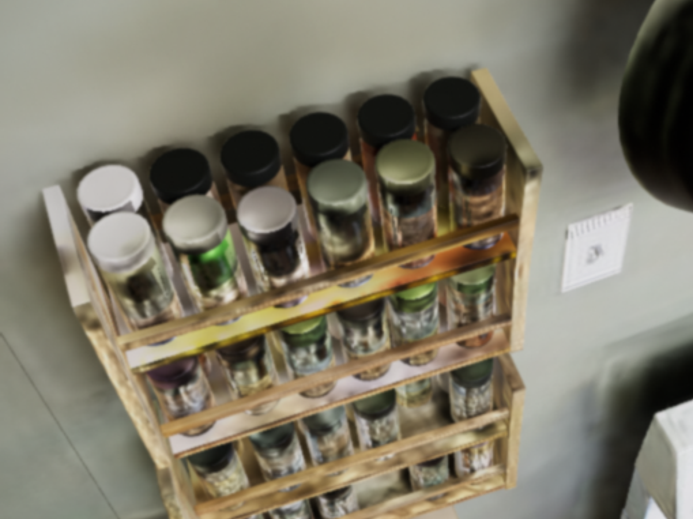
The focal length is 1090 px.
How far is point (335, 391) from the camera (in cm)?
90.1
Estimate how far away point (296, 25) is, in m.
0.711
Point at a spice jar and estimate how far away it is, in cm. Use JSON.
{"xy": [341, 195], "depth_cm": 71.4}
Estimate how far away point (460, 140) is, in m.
0.744
